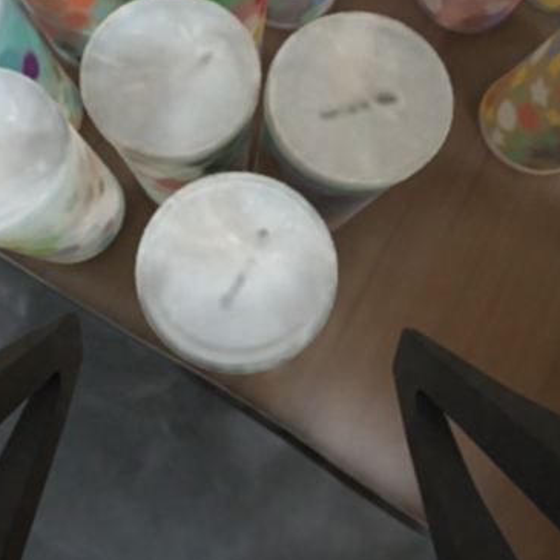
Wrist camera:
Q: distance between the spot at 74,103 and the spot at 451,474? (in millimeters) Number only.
233
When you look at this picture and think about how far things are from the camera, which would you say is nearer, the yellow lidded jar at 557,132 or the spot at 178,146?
spot at 178,146
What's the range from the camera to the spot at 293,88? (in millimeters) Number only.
145
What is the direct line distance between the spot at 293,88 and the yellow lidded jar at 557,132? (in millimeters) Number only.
145
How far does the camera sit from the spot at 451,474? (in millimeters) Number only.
104
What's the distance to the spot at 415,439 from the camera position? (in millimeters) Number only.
112
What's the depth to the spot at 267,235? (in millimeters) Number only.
140
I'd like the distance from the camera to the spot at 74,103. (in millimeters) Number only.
223
